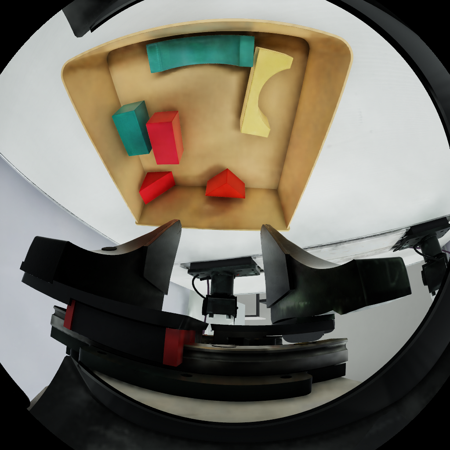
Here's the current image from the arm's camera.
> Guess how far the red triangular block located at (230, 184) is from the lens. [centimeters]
20.7 centimeters
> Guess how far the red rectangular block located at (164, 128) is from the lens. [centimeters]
14.3 centimeters
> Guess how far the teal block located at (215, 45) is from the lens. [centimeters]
9.2 centimeters
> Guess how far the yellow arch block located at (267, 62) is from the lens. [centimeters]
9.2 centimeters
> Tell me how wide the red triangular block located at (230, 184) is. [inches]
1.9 inches
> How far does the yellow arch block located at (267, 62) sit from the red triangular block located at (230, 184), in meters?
0.135 meters
